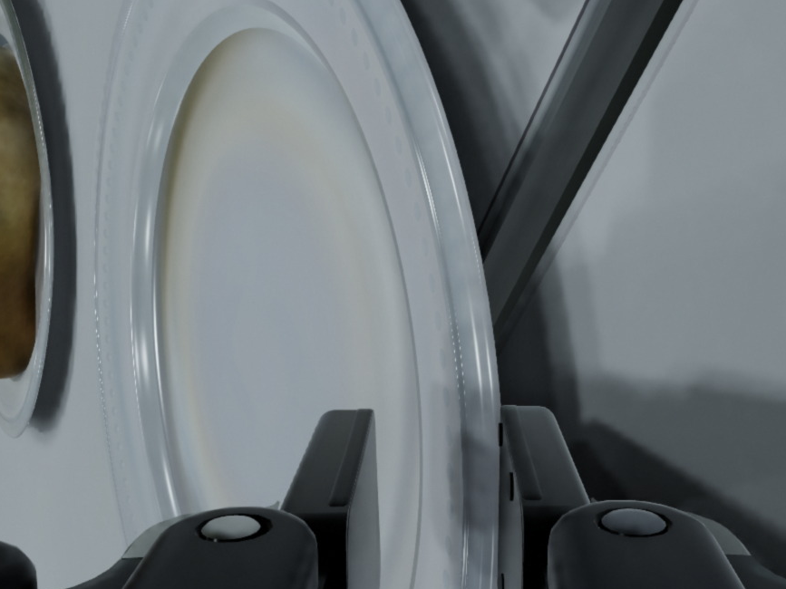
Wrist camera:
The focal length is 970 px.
Is the white plate near (x=17, y=401) at a distance of less than 10 cm from the tips of the gripper fingers? (Y/N)
Answer:
N
